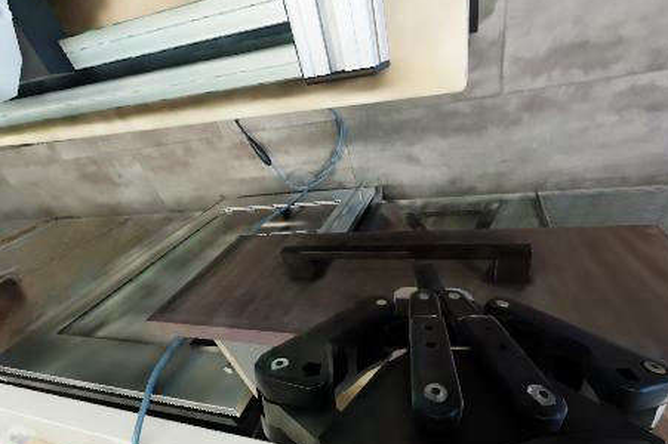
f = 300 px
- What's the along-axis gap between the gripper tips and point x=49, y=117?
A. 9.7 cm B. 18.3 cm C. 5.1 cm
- A
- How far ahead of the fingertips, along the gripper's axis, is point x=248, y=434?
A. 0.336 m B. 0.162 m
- B
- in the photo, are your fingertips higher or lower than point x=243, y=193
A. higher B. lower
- B
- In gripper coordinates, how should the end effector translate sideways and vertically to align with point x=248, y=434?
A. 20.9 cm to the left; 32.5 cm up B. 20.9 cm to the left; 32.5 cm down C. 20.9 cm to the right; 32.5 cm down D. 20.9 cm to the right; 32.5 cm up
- B
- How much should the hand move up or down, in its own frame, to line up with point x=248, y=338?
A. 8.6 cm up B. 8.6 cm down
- B
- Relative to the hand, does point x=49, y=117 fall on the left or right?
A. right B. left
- B
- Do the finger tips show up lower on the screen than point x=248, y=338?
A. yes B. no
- B
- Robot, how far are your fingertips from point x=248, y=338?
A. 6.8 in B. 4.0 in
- A
